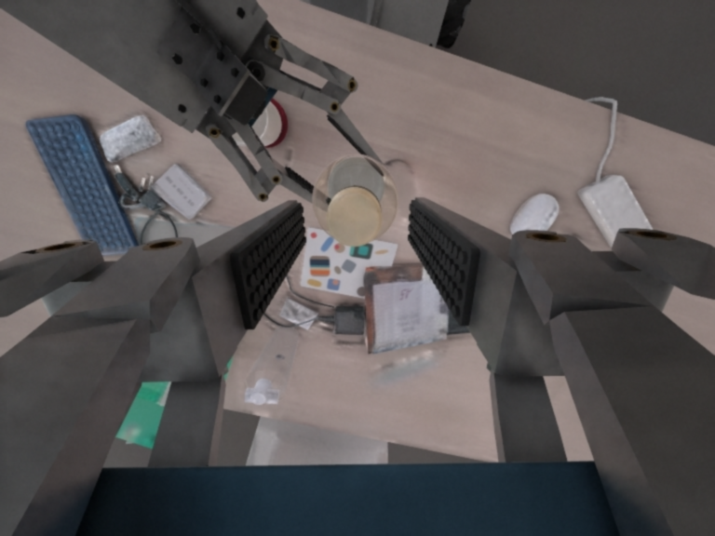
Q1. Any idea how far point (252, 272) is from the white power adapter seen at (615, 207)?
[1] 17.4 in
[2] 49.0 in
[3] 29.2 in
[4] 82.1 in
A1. 3

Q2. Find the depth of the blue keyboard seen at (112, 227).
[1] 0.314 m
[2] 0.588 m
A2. 2

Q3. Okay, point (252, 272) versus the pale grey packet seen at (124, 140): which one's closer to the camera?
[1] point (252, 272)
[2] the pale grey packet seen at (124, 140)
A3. 1

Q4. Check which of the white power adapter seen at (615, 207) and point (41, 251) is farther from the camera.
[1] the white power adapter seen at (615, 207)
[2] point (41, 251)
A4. 1

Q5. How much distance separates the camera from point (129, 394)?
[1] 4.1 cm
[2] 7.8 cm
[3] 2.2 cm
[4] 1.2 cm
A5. 3

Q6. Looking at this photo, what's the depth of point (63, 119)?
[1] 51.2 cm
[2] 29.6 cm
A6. 1

